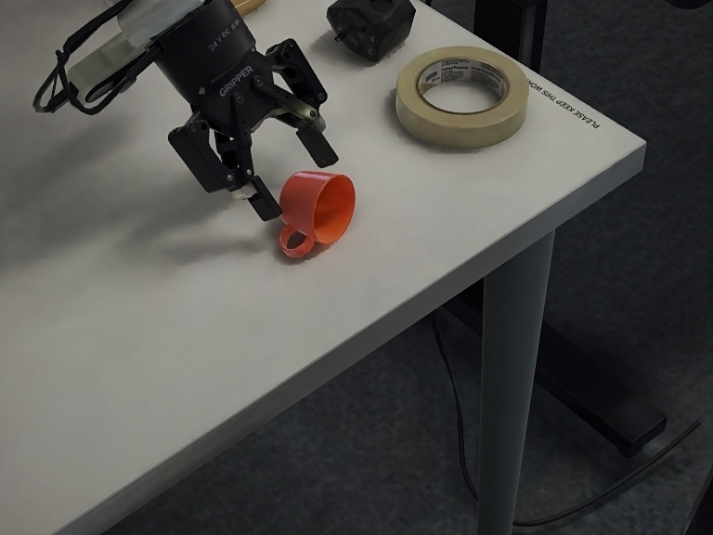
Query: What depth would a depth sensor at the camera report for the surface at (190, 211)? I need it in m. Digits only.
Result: 1.33
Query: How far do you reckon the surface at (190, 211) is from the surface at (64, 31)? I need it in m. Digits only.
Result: 0.29
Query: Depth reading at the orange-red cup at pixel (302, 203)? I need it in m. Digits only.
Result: 1.27
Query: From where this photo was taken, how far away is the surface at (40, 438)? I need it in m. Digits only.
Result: 1.16
